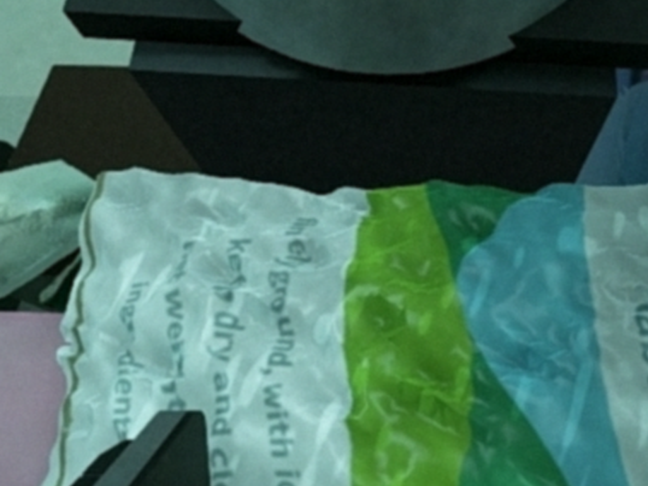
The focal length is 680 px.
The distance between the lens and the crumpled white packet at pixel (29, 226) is 60.3 centimetres.
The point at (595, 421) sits 13.6 centimetres from the camera.
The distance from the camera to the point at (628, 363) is 13.9 centimetres.
